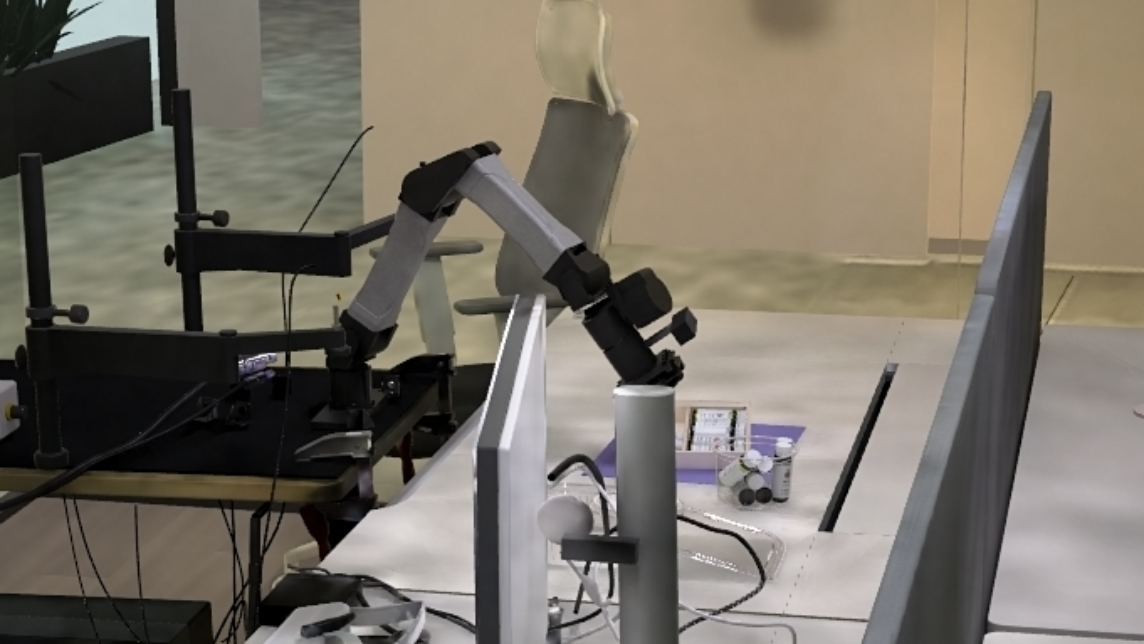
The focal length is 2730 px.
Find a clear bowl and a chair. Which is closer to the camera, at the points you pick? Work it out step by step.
Clear bowl: pixel (741, 491), depth ≈ 360.4 cm
Chair: pixel (587, 187), depth ≈ 539.6 cm
Depths: 360.4 < 539.6
Answer: clear bowl
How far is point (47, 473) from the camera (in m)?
3.73
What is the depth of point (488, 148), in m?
3.80
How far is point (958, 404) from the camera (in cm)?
254.1
